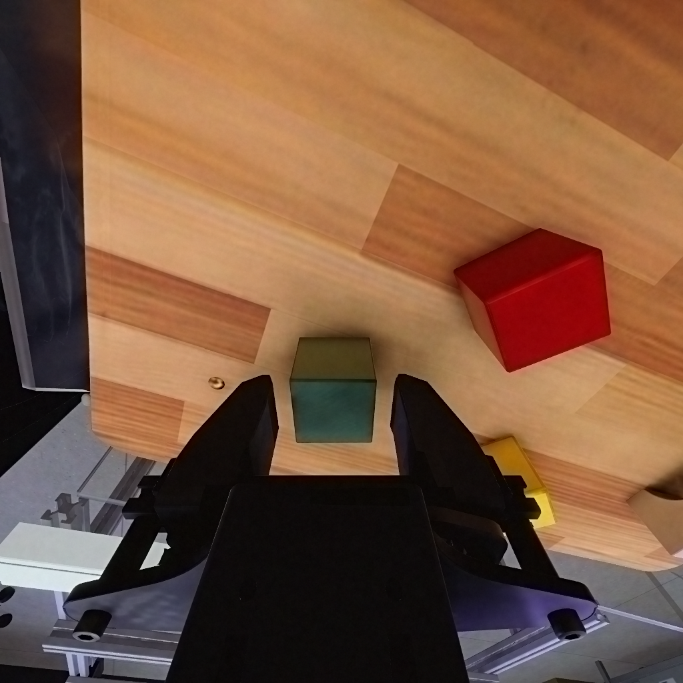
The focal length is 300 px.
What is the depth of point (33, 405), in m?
0.254
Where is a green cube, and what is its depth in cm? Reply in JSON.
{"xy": [328, 402], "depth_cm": 10.3}
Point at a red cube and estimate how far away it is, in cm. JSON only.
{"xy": [508, 299], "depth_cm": 8.4}
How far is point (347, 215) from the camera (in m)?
0.100
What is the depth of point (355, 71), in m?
0.081
